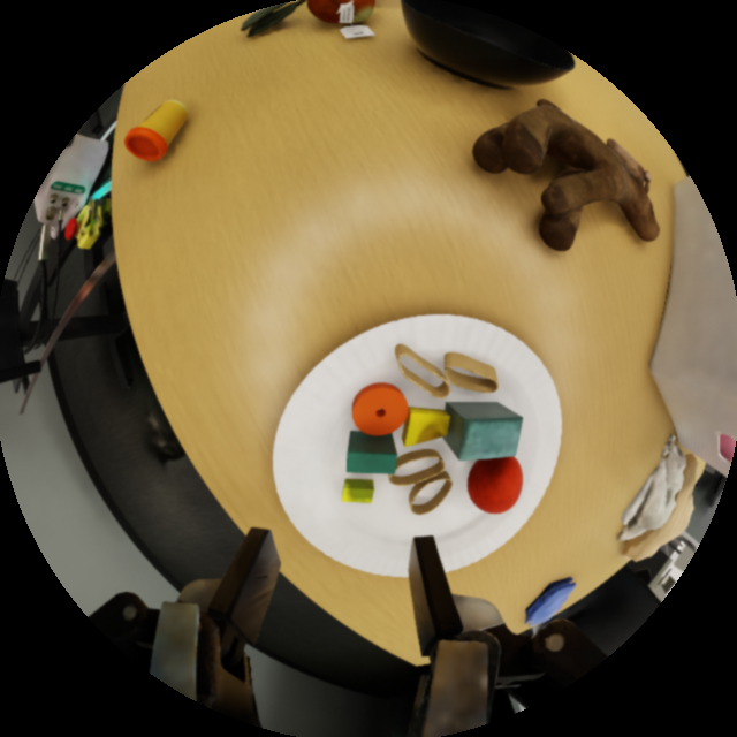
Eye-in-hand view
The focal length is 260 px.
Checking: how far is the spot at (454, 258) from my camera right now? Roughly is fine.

16 centimetres

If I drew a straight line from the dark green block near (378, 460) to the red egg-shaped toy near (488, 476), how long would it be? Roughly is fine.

7 centimetres

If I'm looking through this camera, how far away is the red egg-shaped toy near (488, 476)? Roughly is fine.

14 centimetres

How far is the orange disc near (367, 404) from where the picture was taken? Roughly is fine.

16 centimetres

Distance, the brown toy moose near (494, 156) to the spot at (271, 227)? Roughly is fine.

16 centimetres

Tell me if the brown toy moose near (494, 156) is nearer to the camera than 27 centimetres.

yes

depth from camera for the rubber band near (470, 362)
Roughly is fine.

15 centimetres

